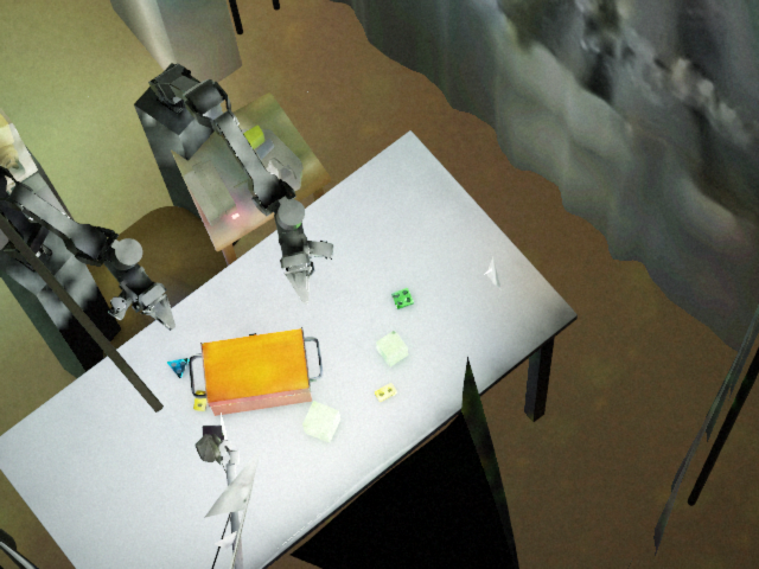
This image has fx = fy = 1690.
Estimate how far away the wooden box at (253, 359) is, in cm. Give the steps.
True span ~ 16.5 cm
Edge pixels: (250, 334), (261, 408)
Apparent span = sqrt((261 - 250)**2 + (408 - 334)**2) = 75 px
Depth = focal length * true span / apparent span = 1690 * 16.5 / 75 = 371.8 cm
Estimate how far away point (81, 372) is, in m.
4.363
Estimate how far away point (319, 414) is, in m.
3.622
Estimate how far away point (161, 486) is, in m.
3.629
